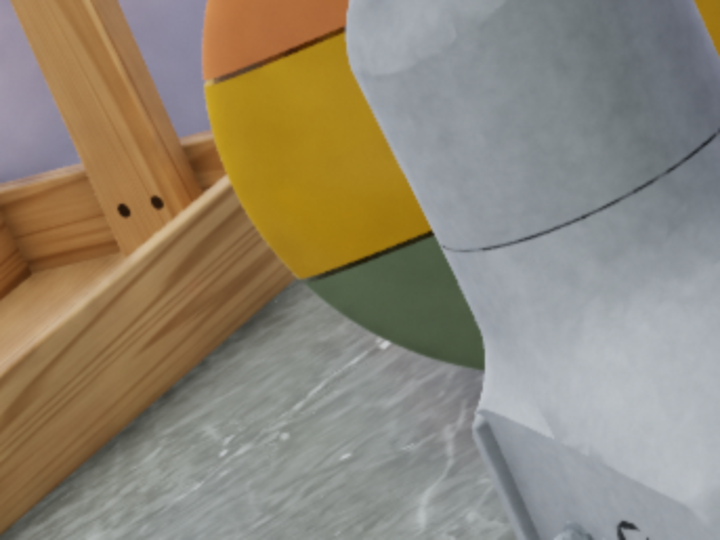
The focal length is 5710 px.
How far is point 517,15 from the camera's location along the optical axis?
1.814m

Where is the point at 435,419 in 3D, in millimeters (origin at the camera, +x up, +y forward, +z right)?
(-58, 2224, 29)

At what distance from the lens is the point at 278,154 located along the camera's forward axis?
6.920 feet

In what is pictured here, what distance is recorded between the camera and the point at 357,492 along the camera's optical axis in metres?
2.185

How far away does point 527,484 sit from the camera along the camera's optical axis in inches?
74.26

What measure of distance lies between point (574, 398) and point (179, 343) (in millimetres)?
624

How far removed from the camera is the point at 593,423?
1831 mm

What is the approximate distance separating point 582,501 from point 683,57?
14.8 cm

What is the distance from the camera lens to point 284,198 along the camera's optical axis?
211.6 centimetres

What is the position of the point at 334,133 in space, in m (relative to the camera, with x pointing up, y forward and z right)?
(0.050, 2.101, -0.009)

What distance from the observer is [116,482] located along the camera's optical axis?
7.709ft

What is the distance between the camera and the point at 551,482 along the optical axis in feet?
6.135

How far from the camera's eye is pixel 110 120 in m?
2.582

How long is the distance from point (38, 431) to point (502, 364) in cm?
53.5

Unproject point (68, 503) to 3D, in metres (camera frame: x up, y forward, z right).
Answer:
(-0.096, 2.355, -0.120)

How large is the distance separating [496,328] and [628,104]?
0.306ft
